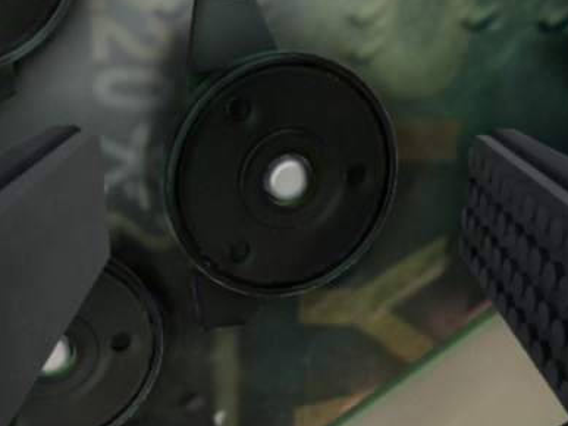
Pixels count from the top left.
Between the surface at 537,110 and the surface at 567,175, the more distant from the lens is the surface at 537,110.
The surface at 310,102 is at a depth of 11.6 centimeters.
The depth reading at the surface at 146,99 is 13.0 centimeters.
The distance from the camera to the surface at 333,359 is 14.9 centimeters.
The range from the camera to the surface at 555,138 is 13.3 centimeters.
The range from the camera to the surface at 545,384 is 14.7 centimeters.
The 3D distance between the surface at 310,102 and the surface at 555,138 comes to 5.3 centimeters.
